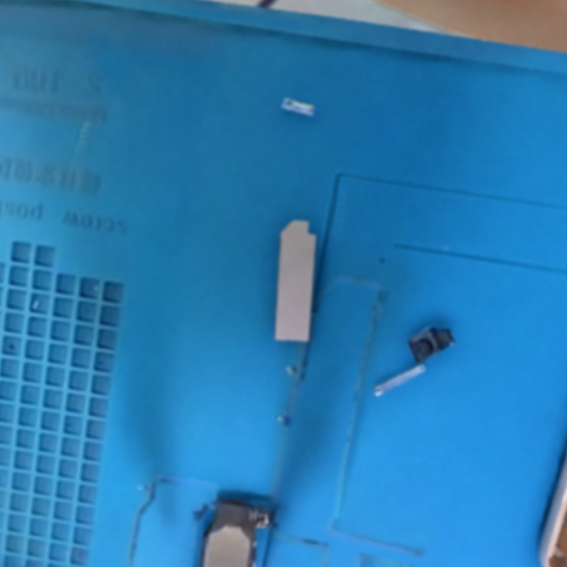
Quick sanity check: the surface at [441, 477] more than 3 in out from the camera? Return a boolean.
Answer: True
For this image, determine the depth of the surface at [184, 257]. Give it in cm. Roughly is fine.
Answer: 20 cm
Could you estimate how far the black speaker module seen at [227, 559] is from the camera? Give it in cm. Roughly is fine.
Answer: 20 cm
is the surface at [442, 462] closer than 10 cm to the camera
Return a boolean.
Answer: False
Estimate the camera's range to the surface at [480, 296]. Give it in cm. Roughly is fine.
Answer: 20 cm
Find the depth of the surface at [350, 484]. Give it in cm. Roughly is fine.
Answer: 21 cm
